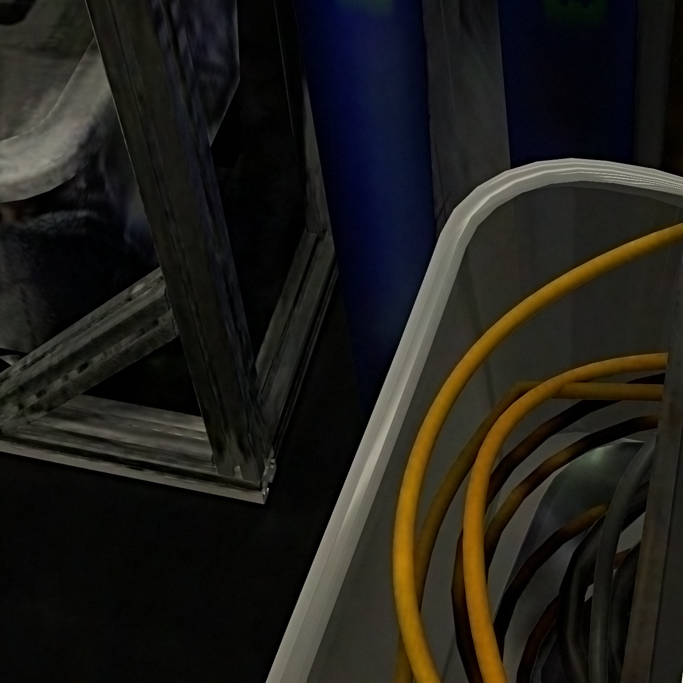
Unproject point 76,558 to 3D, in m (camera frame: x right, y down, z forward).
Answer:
(-0.229, 0.188, 1.079)

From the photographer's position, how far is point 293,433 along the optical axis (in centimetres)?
114.3

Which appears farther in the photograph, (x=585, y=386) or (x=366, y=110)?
(x=366, y=110)

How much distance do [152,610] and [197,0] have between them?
1.704 feet

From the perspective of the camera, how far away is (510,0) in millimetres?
746

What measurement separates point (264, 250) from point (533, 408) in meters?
0.908

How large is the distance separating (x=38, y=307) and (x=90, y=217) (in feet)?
0.339

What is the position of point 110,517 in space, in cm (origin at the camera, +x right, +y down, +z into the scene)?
(-20.4, 15.5, 110.2)

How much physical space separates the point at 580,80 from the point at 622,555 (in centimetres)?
39.4

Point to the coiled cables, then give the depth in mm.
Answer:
[603, 644], 340 mm

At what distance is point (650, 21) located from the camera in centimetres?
85.3

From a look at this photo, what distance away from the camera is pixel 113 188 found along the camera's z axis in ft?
3.182

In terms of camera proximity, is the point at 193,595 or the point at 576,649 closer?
the point at 576,649

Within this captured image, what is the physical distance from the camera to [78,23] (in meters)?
0.941

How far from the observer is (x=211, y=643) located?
102.5 cm

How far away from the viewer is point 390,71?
2.628 ft

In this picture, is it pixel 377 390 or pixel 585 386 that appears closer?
pixel 585 386

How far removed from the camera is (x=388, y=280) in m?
0.956
